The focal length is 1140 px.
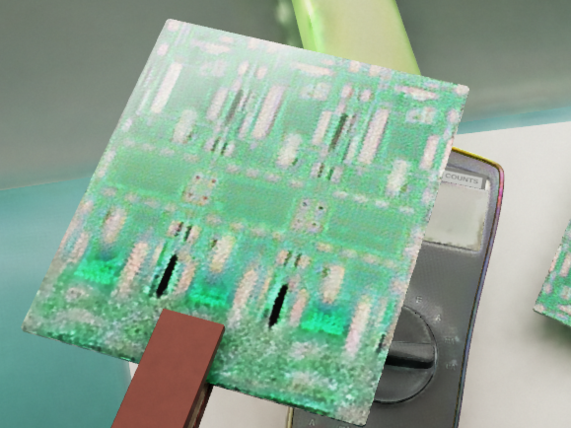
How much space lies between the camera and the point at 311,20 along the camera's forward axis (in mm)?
674

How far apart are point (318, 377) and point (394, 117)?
0.371ft

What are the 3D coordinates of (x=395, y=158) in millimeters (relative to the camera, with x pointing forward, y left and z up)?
(443, -43, 22)

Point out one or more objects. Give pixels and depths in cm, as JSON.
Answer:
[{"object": "green circuit board", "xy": [237, 161], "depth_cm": 44.8}]

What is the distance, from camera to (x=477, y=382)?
0.592m

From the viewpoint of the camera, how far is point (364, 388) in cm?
39.8

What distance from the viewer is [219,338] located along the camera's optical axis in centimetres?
40.5

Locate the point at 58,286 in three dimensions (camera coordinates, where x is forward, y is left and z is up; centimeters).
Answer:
(42.8, 8.4, -2.7)

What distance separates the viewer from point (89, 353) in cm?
58.6

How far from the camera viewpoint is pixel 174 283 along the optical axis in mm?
424

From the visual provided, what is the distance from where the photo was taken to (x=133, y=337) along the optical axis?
1.361 ft

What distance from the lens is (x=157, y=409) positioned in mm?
391
